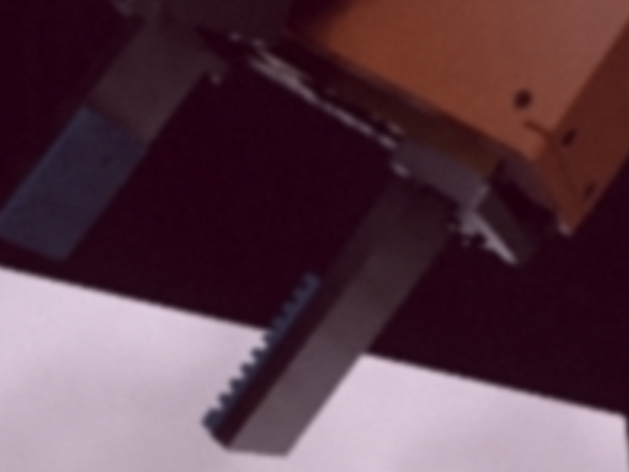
Does pixel [441, 454] or pixel [168, 322] sit farther from the camera? Format: JSON Answer: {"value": "pixel [168, 322]"}
What's the distance to pixel [142, 383] from the camera position? Use inches. Format: JSON Answer: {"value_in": 17.0}
How far does the camera sit from pixel [422, 354]? Use inches. Format: JSON Answer: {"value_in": 58.1}
